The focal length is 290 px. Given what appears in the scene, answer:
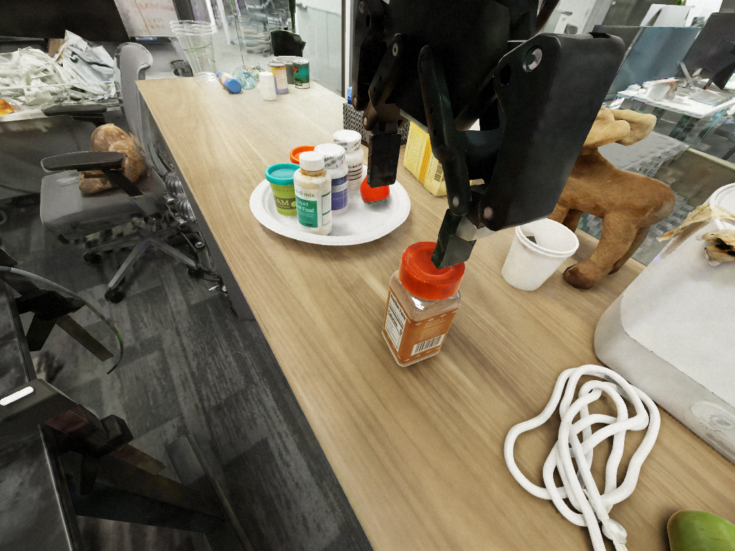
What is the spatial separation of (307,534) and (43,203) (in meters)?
1.703

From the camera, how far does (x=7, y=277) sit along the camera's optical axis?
0.365m

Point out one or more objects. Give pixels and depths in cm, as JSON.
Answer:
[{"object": "white paper cup", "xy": [527, 273], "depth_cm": 31.3}, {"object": "office chair", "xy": [60, 198], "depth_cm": 132.0}, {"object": "white green label bottle", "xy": [315, 209], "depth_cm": 34.1}]

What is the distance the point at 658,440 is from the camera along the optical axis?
0.741 feet

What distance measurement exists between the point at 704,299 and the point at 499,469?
18.1cm

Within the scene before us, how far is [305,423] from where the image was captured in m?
1.207

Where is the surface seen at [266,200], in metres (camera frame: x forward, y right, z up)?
(0.401, -0.137, 0.103)

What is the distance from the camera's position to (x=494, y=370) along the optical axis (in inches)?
10.24

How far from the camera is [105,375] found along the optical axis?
4.279 ft

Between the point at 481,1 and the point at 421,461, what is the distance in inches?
9.86

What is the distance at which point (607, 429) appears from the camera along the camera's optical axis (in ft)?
0.696

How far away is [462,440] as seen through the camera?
0.219 m

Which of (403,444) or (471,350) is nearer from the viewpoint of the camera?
(403,444)

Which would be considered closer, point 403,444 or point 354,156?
point 403,444

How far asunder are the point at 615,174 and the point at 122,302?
6.660 ft

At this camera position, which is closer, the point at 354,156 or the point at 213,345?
the point at 354,156

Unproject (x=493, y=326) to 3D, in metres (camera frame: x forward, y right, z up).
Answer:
(0.295, 0.130, -0.052)

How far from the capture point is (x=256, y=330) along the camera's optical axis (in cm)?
150.3
